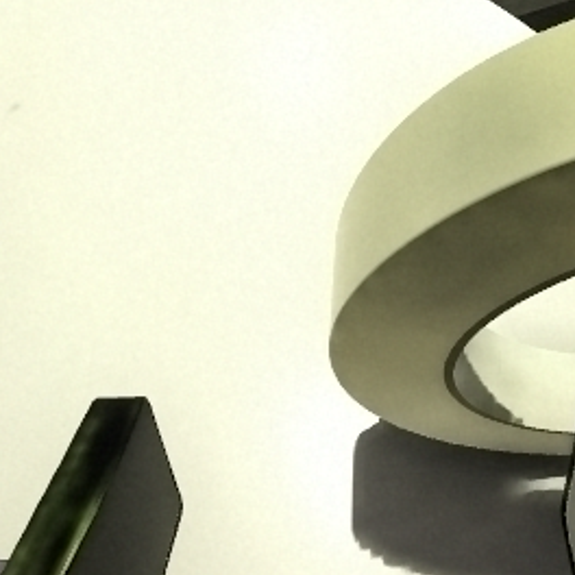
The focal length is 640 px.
Measured from the camera, the spot at pixel x=366, y=528 is 13.2 centimeters away.
By my estimate, the spot at pixel x=136, y=375 is 16.0 centimeters from the camera.
In this image, the depth of the spot at pixel x=332, y=240 is roughly 17.1 centimeters.
